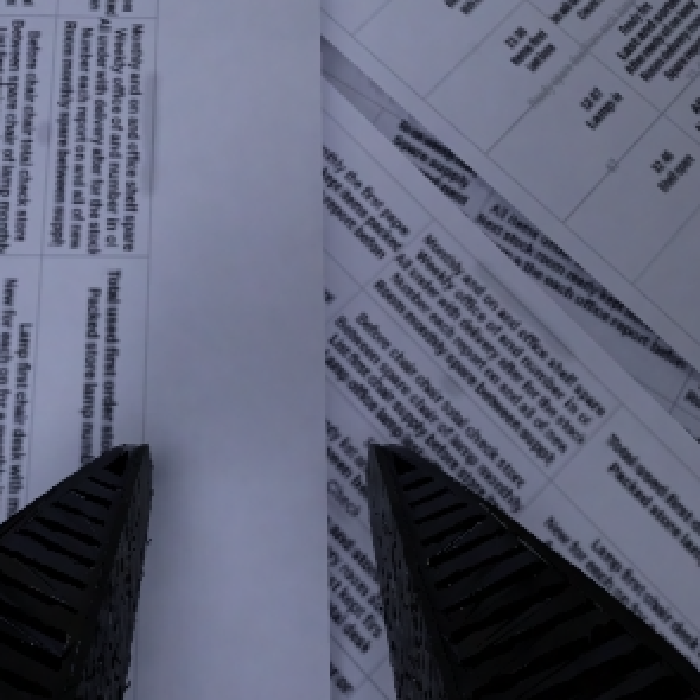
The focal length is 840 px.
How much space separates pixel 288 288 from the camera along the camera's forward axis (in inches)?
5.56

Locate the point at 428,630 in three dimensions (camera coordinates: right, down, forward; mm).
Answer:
(8, 28, 95)

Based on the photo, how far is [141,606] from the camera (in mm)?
135

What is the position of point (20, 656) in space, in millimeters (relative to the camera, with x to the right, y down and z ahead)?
(-33, 30, 87)

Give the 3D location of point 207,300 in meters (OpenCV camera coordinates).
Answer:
(-0.024, -0.009, 0.139)

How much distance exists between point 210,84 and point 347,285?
43 millimetres

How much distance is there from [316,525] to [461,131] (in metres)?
0.073

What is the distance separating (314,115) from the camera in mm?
144

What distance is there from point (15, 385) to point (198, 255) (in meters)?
0.036

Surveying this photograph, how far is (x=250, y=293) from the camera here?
0.461ft

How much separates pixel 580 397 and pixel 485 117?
5.2cm

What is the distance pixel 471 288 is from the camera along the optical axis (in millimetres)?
149

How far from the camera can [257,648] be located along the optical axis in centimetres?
13.7

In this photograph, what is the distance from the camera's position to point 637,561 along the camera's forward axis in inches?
5.88

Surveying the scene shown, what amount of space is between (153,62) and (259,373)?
58 mm

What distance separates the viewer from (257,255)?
0.141m

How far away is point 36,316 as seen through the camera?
13.5 centimetres
